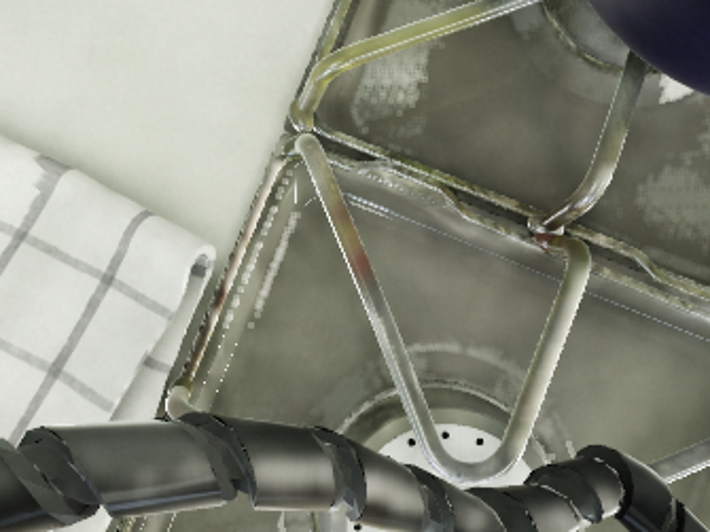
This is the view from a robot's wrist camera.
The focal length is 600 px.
Depth estimate for point <448, 64>, please.
A: 386 millimetres
B: 260 millimetres
Answer: B
Under 200 millimetres from the camera, point <634, 348>?
A: No
B: Yes
Answer: A
camera to point <196, 176> distance pls
A: 354 millimetres
B: 552 millimetres
C: 227 millimetres
Answer: C
